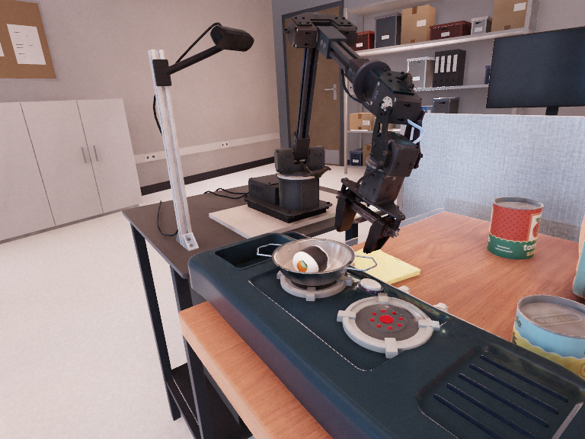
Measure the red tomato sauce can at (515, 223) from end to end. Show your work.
True size: about 10.3 cm
Opposite edges: (510, 259), (519, 197)
Size in the image = sqrt((519 - 510)^2 + (259 - 197)^2) = 63 px
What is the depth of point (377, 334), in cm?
31.6
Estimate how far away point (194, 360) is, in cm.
73.2
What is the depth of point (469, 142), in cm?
79.7
